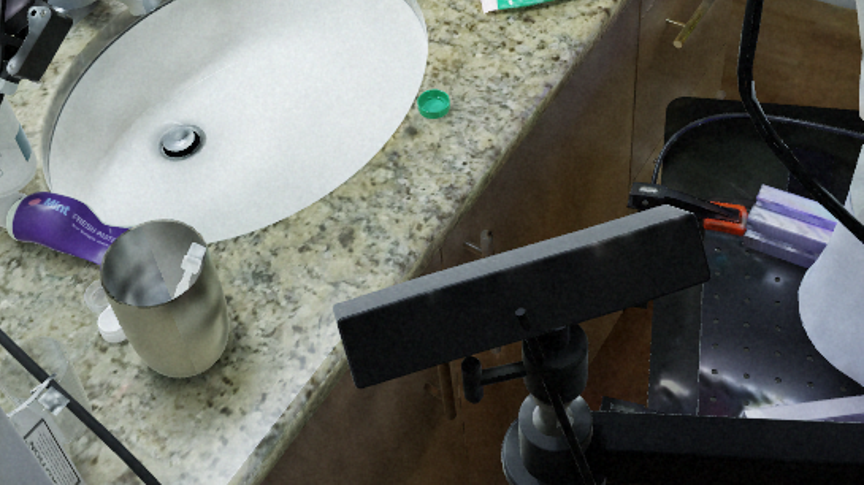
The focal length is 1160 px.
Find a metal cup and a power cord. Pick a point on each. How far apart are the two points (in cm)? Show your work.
Metal cup: at (132, 273), depth: about 90.5 cm
Power cord: at (38, 431), depth: about 83.3 cm
Difference across the image: about 11.6 cm
Depth difference = 90.5 - 83.3 = 7.2 cm
Total distance = sqrt(difference across the image^2 + depth difference^2) = sqrt(11.6^2 + 7.2^2) = 13.7 cm
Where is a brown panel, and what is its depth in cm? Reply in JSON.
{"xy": [714, 80], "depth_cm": 173.7}
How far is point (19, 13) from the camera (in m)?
0.909
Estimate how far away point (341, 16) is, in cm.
132.1
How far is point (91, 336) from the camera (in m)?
0.949
